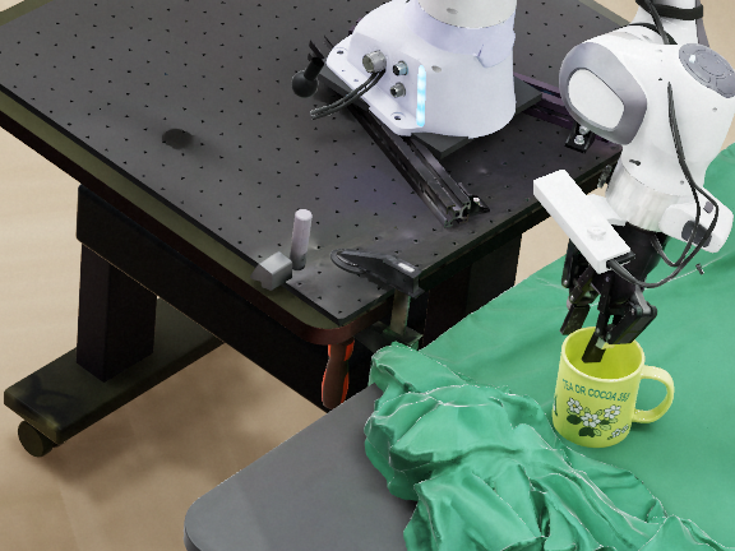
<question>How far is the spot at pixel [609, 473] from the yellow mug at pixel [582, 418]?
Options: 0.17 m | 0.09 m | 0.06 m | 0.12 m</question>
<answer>0.06 m</answer>
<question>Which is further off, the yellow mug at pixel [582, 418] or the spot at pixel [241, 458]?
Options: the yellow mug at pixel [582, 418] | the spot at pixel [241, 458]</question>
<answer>the spot at pixel [241, 458]</answer>
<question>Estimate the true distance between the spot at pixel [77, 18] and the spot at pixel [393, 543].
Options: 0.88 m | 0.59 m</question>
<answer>0.88 m</answer>
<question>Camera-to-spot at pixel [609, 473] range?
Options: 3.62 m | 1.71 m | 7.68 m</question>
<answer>3.62 m</answer>
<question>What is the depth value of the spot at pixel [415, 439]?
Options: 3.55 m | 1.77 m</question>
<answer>3.55 m</answer>
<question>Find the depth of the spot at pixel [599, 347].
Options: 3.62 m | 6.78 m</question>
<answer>3.62 m</answer>
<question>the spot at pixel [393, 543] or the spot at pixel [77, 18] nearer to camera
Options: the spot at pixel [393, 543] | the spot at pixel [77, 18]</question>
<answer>the spot at pixel [393, 543]</answer>
